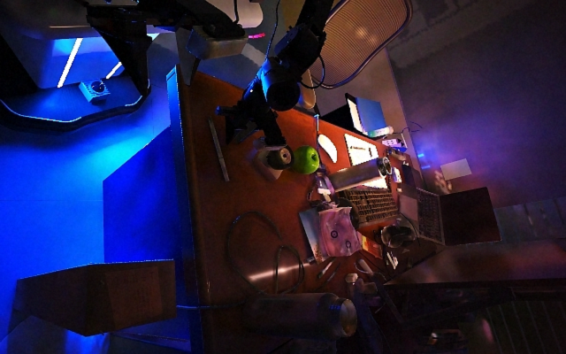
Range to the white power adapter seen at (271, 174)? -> 0.678 metres
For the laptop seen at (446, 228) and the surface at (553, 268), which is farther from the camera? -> The laptop seen at (446, 228)
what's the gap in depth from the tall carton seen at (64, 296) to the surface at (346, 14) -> 0.835 metres
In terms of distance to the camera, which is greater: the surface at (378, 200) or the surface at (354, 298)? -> The surface at (378, 200)
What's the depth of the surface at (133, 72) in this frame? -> 0.331 metres
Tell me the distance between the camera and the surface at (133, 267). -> 0.391 metres
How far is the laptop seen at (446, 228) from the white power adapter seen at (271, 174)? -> 1.041 metres
